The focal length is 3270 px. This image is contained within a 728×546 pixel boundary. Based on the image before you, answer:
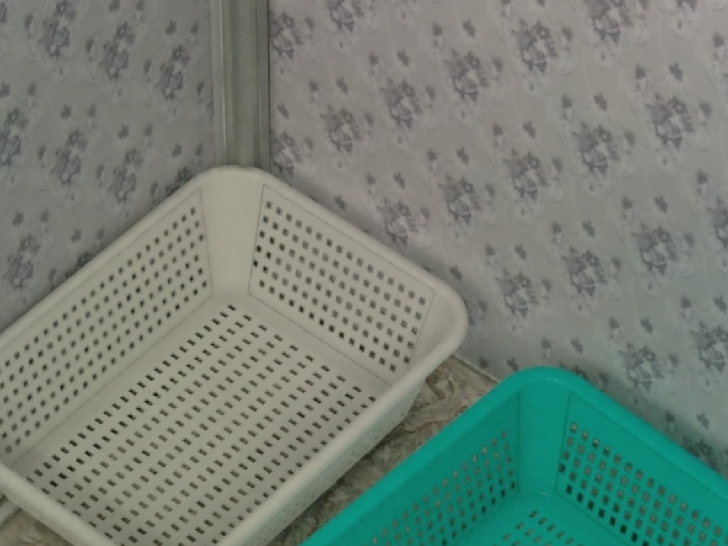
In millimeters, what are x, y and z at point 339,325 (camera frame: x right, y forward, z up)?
(-19, 2543, -41)

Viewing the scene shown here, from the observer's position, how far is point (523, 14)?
2.275m

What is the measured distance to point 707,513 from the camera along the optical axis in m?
2.357

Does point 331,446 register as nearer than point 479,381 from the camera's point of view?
Yes

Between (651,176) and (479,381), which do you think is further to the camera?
(479,381)

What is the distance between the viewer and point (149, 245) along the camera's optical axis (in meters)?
2.515

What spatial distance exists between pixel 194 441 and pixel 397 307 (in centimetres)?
18.6

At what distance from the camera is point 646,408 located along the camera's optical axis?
2.457m

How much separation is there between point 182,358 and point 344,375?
127mm

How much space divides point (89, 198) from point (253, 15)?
0.603ft

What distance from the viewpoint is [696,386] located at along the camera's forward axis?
2.399 metres

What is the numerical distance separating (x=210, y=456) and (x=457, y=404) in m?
0.197

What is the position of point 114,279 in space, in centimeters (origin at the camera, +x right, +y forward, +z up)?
(-19.0, 249.5, -0.5)

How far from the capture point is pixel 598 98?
2.275 m

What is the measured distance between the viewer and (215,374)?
254.3 cm

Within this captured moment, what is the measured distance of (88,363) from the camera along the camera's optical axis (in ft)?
8.426

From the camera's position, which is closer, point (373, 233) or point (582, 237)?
point (582, 237)
